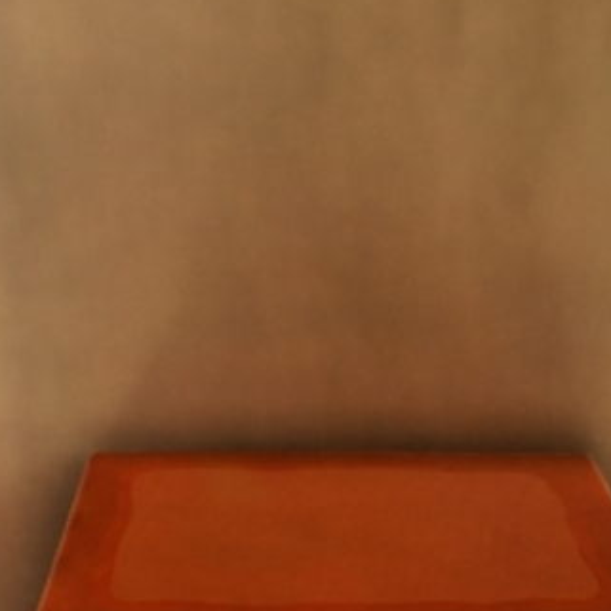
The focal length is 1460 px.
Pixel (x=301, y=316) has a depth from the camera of 10 centimeters.
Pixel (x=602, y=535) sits 9 centimeters from the camera.
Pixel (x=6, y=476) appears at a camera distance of 11 centimeters.
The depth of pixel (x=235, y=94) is 10 centimeters.
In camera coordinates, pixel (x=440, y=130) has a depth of 10 centimeters.
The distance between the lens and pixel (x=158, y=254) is 10 centimeters.
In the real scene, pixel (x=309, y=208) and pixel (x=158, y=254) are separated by 1 centimeter, point to point.
